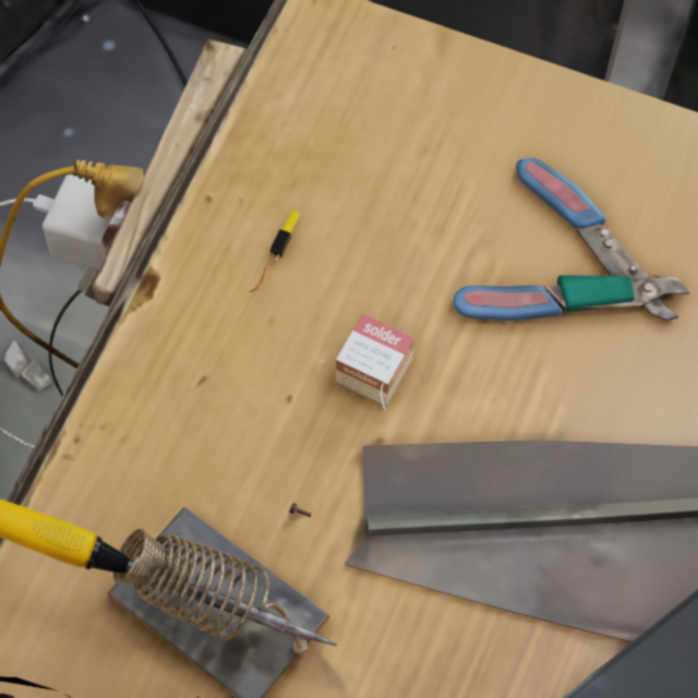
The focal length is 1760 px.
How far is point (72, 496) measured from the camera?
3.423 ft

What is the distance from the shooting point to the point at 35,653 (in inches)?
39.42

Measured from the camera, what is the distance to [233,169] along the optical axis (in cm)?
114.4

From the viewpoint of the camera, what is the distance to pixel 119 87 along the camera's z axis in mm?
2153

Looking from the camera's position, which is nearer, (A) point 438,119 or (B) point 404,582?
(B) point 404,582

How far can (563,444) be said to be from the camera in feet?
3.47

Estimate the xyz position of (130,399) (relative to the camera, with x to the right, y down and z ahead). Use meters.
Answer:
(-0.133, 0.031, 1.072)

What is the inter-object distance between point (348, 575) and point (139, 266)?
245 millimetres

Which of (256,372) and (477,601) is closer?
(477,601)

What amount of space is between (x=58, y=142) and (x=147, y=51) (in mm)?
167

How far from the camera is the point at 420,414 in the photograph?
42.09 inches

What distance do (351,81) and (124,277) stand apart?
203mm

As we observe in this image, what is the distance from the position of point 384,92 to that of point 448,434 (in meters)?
0.25

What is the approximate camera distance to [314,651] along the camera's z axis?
3.293 feet

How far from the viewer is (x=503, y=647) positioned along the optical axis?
39.60 inches

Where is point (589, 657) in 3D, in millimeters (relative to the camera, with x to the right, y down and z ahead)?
(137, 176, 1004)

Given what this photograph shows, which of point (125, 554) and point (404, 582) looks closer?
point (125, 554)
